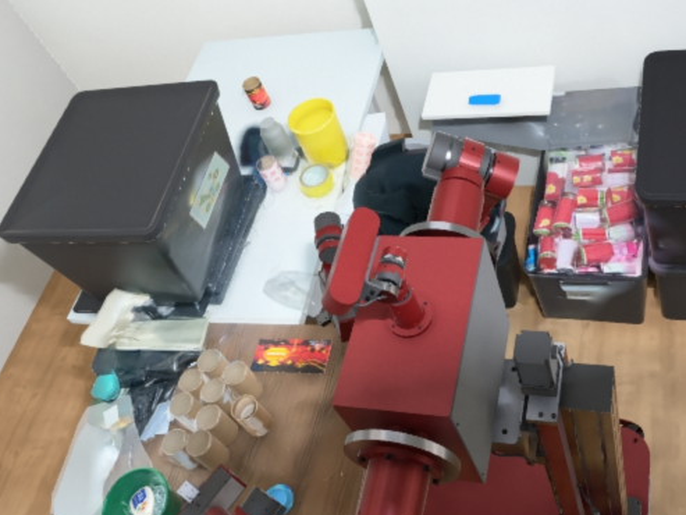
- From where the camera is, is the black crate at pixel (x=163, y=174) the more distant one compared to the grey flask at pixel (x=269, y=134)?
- no
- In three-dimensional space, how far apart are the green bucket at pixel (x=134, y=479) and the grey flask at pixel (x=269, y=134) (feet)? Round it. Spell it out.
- three feet
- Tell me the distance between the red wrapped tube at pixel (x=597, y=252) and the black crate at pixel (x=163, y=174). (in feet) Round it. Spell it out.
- four feet
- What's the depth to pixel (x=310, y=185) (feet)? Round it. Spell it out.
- seven feet
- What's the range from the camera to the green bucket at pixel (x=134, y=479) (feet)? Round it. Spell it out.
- six feet
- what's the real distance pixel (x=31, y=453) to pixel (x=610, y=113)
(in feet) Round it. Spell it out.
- eight feet
